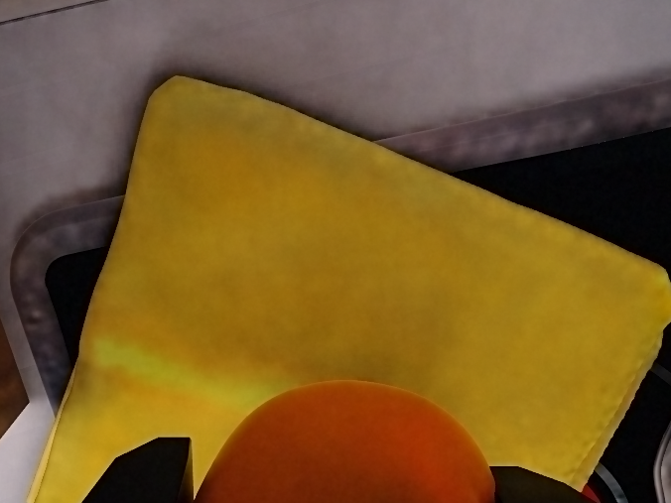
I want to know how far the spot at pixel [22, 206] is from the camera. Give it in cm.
15.1

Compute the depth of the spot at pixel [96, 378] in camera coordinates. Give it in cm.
14.9

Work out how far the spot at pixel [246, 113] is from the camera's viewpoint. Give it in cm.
13.8

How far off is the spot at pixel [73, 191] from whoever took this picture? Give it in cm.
15.0

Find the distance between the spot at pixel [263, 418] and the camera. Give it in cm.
10.4

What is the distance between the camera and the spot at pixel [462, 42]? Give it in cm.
14.3

